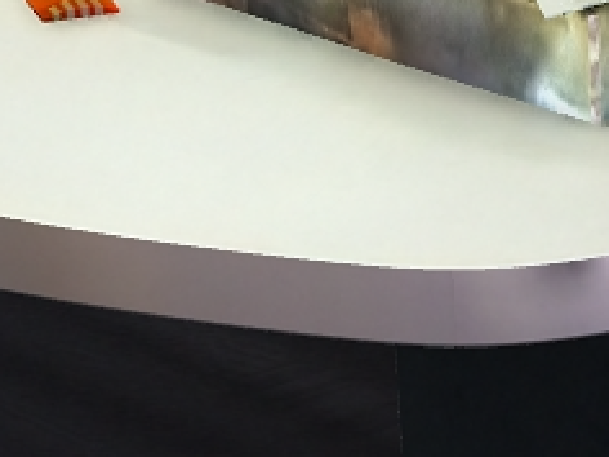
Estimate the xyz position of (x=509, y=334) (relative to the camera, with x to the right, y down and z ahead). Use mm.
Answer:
(72, 37, 2760)

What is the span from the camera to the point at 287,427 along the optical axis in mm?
4748

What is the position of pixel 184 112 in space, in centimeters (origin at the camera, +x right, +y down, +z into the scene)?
(-4.5, -4.3, 293.6)

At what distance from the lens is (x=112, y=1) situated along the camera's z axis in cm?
306.4

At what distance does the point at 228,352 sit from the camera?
16.006 feet

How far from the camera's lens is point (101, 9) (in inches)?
120.16

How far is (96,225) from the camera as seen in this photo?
2.82 meters

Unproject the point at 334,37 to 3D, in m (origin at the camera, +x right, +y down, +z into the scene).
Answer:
(0.011, -0.073, 3.001)

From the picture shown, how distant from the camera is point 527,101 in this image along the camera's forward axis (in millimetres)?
2918

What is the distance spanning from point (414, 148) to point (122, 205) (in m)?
0.12

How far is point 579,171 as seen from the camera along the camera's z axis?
284.3 centimetres

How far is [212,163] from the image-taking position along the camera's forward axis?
2877 millimetres

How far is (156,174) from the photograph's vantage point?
287.0cm
